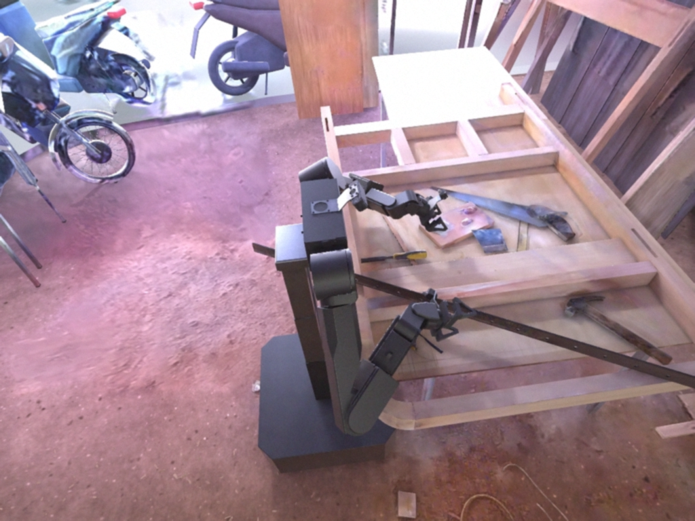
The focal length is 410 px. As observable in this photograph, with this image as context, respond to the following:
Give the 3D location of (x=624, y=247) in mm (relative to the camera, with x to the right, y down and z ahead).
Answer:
(1033, -49, 1525)

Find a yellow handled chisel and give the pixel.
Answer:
(408, 254)

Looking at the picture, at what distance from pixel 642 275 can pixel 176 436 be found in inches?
84.38

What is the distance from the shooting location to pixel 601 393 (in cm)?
113.1

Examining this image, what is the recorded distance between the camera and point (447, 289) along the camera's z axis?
1.394m

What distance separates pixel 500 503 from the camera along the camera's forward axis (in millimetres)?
1761

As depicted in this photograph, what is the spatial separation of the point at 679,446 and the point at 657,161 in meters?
1.389

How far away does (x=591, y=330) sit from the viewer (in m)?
1.337

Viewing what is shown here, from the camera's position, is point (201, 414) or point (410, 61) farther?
point (410, 61)

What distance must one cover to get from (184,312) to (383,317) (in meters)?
1.643

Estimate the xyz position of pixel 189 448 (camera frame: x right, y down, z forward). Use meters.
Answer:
(-0.774, 0.924, 2.003)

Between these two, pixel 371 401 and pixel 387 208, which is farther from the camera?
pixel 387 208

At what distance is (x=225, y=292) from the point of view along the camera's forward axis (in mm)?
2653

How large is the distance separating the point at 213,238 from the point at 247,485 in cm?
172.9

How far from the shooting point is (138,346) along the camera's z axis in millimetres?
2418

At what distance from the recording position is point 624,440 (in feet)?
6.250

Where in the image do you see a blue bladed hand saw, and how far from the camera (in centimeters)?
(531,216), 169.4 centimeters

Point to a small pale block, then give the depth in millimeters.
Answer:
[403,508], 1750 millimeters

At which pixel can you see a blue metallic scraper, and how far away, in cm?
[490,245], 160.1 cm

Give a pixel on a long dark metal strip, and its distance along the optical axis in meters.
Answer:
[568, 342], 1.190 meters

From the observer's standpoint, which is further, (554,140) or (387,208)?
(554,140)

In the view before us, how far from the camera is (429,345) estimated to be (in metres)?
1.335
